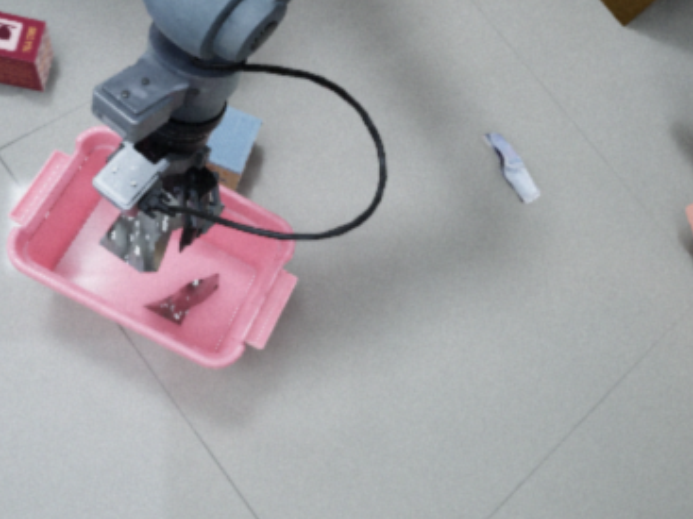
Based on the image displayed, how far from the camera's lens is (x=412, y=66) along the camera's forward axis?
107.3 cm

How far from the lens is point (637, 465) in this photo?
100.4 centimetres

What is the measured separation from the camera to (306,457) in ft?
2.88

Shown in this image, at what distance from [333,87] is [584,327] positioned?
0.67m

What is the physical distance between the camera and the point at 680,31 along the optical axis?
49.40 inches

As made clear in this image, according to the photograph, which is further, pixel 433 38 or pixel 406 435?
pixel 433 38

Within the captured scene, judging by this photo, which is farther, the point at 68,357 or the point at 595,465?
the point at 595,465

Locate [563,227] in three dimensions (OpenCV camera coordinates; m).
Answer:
(0.340, -0.052, 1.073)

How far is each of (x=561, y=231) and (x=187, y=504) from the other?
67.3 cm

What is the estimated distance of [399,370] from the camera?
3.085 ft

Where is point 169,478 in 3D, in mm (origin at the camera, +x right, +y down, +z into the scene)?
(-214, 263, 826)

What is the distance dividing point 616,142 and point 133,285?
813 millimetres

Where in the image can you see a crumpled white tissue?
[507, 161]

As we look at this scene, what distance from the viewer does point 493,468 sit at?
0.94m

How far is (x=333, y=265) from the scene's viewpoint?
3.123ft

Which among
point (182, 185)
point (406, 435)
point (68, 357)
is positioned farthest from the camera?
point (406, 435)

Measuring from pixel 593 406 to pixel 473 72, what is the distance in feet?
1.80

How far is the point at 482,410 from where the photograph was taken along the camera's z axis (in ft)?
3.15
